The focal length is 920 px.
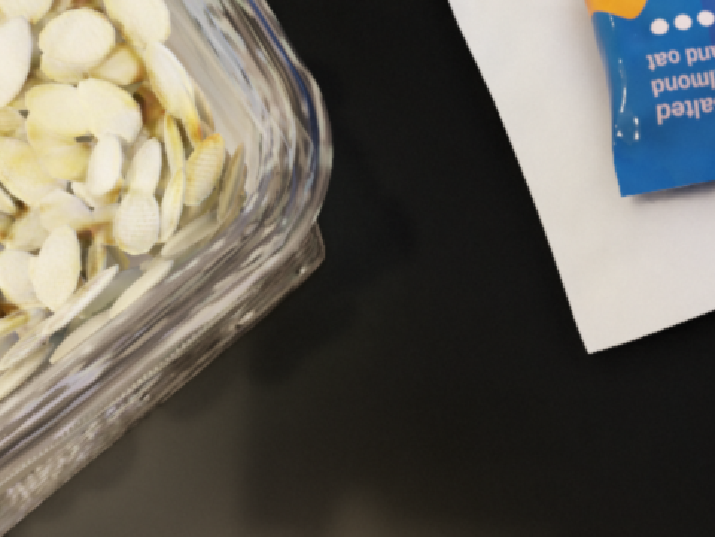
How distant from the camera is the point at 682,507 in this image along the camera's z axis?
0.703 feet

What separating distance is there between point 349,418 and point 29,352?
0.253ft

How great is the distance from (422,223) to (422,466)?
2.30 inches

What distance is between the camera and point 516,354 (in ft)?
0.723

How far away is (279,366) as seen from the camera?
0.732 ft

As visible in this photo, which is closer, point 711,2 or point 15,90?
point 15,90

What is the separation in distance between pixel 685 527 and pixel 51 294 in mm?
151

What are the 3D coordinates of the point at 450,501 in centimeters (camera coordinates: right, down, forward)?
(2.2, 5.5, 21.7)

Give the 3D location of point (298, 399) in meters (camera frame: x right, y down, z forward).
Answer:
(-0.014, 0.031, 0.222)

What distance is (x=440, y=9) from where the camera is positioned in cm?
23.2

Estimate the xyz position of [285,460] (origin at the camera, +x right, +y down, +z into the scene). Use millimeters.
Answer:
(-17, 46, 220)

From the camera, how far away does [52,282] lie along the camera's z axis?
176 mm

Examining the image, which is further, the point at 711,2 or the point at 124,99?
the point at 711,2

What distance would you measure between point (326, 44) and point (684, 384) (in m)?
0.121

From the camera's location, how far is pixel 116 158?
17.8 cm

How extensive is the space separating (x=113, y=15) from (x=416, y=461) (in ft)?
0.394

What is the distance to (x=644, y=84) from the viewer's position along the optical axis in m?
0.210

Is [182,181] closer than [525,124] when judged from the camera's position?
Yes

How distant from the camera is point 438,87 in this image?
22.9cm

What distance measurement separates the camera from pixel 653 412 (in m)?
0.217

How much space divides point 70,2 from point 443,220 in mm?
97
